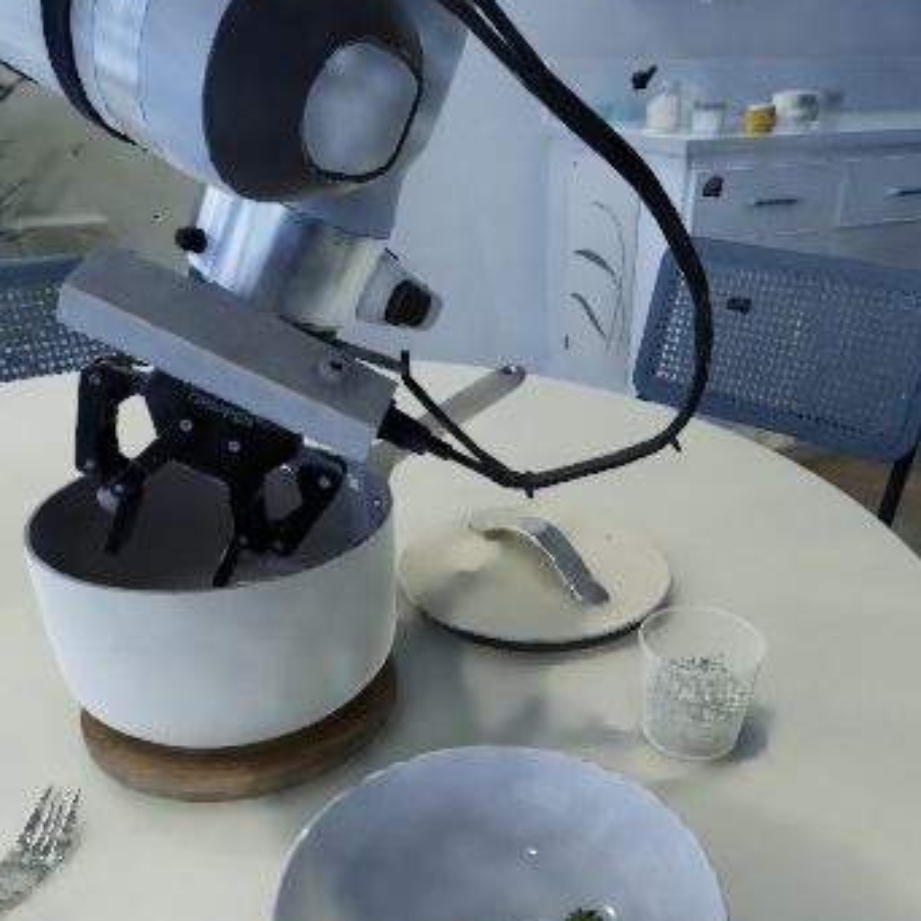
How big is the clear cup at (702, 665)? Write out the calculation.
Real span ≈ 8.8 cm
Edges: (702, 606), (702, 758)
Span in pixels = 758 − 606 = 152 px
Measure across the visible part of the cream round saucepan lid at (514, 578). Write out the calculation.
Real span ≈ 19.8 cm
Edges: (398, 578), (672, 578)
Span in pixels = 672 − 398 = 274 px
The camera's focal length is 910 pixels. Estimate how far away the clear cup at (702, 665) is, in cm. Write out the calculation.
Distance from the camera = focal length × real span / span in pixels = 910 × 8.8 / 152 = 52.7 cm
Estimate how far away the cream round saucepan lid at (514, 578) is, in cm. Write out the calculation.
Distance from the camera = focal length × real span / span in pixels = 910 × 19.8 / 274 = 65.8 cm
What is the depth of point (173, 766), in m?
0.489
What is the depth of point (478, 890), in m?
0.418
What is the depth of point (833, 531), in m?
0.764
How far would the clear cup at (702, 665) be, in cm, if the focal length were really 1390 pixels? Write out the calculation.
Distance from the camera = focal length × real span / span in pixels = 1390 × 8.8 / 152 = 80.5 cm
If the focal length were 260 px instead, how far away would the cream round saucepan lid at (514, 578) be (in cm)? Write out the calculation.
Distance from the camera = focal length × real span / span in pixels = 260 × 19.8 / 274 = 18.8 cm
